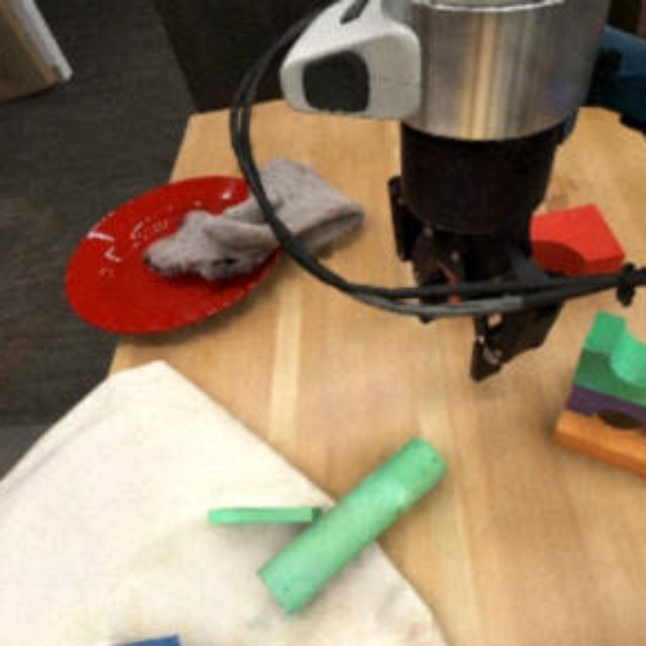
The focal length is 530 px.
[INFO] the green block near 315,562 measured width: 3.6 centimeters
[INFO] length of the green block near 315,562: 14.8 centimeters
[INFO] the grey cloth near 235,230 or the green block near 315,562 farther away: the grey cloth
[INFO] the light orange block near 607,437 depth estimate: 37.9 centimeters
